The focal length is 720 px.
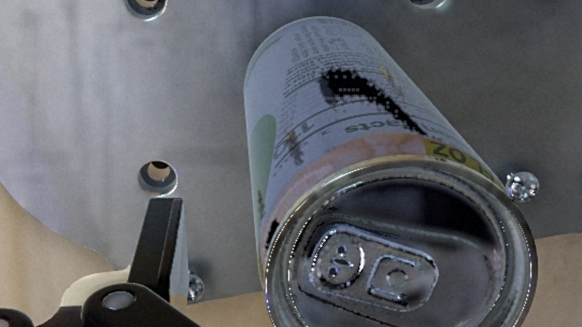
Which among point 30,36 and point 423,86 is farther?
point 423,86

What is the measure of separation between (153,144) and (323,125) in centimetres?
12.9

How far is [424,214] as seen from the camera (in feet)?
0.459

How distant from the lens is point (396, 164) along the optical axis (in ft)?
0.434

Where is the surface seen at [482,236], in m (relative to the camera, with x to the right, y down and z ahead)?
(0.036, 0.014, 0.143)

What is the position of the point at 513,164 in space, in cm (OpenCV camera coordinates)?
(8.3, 0.0, 28.5)

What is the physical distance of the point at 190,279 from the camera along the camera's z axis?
0.281 meters

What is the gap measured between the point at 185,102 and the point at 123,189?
0.043 metres

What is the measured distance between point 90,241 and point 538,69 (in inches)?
7.10

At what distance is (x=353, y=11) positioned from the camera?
0.843ft

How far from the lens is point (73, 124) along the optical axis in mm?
264

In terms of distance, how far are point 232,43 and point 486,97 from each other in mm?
95

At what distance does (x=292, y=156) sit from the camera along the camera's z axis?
15.2 centimetres

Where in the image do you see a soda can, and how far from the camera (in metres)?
[346,128], 0.148 metres

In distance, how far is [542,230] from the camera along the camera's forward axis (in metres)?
0.297

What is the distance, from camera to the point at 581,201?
29.3 centimetres

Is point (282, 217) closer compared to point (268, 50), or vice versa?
point (282, 217)
